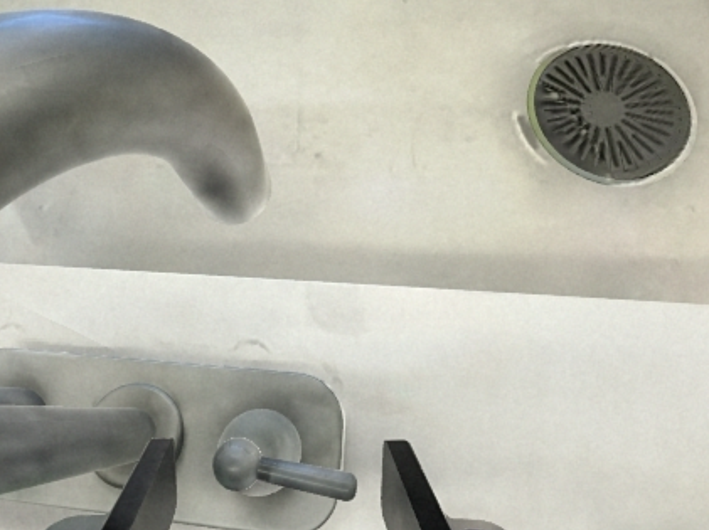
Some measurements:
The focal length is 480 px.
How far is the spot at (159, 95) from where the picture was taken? Its depth is about 6.3 cm.
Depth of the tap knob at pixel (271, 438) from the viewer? Somewhere near 14.4 cm.
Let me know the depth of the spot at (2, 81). Looks like 4.6 cm.
